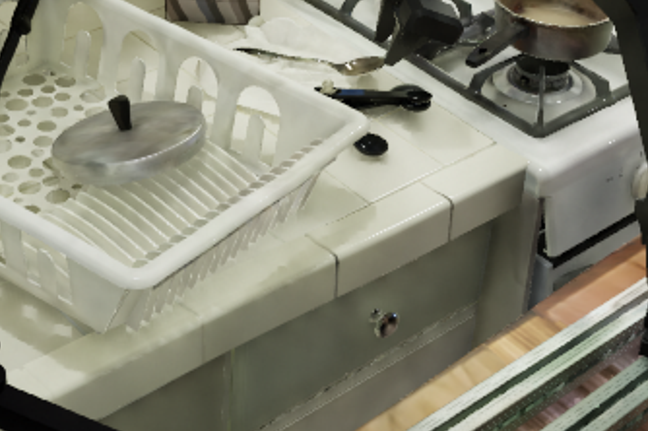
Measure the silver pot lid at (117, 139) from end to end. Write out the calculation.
True size ~ 15.2 cm
Opposite edges: (52, 156), (205, 118)
Size in pixels = sqrt((205 - 52)**2 + (156 - 118)**2) = 158 px
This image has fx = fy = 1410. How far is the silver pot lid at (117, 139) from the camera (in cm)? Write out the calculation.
Distance from the camera = focal length * true size / size in pixels = 1410 * 15.2 / 158 = 135.6 cm
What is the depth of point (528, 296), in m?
1.619
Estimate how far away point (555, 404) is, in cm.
129.4
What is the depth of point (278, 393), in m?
1.442
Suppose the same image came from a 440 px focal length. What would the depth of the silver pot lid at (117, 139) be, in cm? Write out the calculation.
Distance from the camera = focal length * true size / size in pixels = 440 * 15.2 / 158 = 42.3 cm
